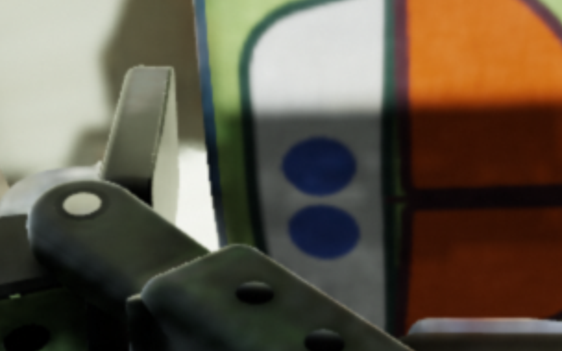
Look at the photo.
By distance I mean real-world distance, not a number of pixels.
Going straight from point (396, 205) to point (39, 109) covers 10.5cm.
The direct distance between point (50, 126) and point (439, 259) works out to 10.6cm.
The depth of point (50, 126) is 22.2cm.
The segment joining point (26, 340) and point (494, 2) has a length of 6.6cm.
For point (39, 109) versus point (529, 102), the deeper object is point (39, 109).
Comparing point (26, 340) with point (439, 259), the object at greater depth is point (439, 259).
